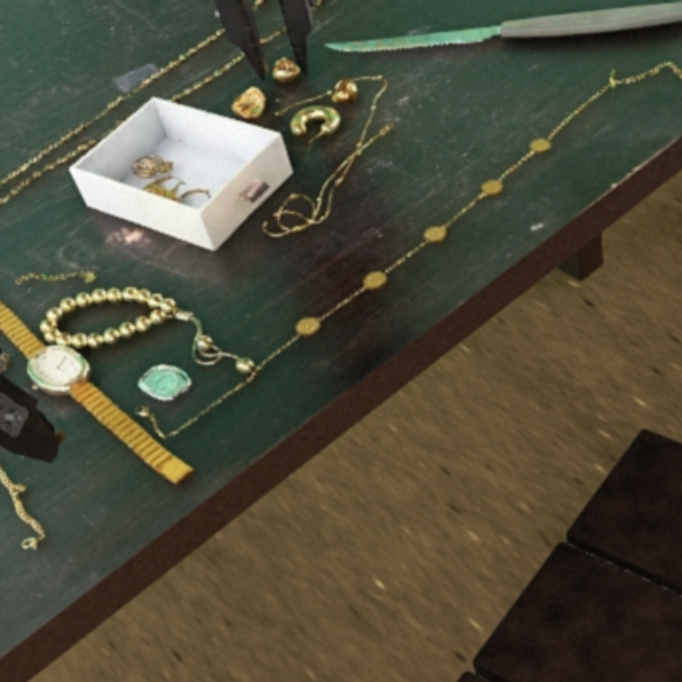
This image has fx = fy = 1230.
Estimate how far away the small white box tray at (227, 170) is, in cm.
64.0
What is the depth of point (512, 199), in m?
0.595
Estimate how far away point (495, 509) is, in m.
1.339
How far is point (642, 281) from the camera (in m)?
1.547
